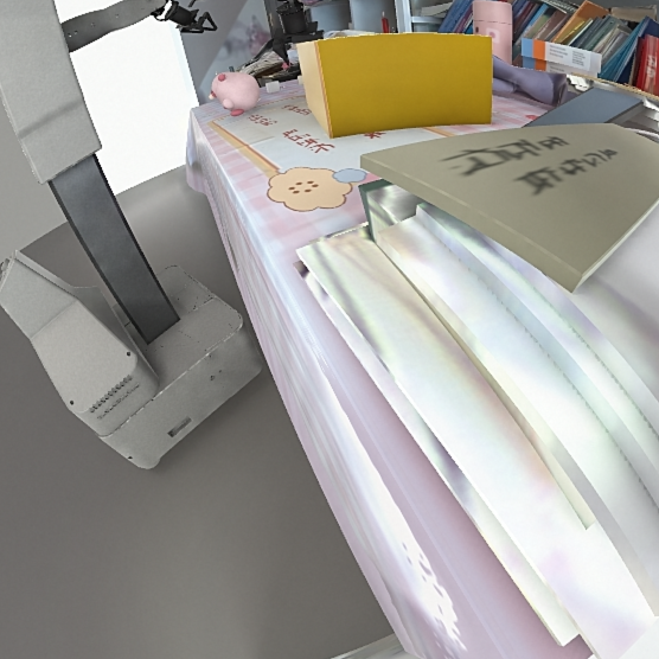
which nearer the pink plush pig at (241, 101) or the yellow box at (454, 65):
The yellow box
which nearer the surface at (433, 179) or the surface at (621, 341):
The surface at (621, 341)
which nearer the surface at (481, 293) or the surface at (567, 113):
The surface at (481, 293)
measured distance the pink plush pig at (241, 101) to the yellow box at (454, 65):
41.4 centimetres
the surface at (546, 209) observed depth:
8.7 centimetres
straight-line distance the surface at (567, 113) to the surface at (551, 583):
41.9 centimetres
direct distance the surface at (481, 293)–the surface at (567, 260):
2.8 centimetres
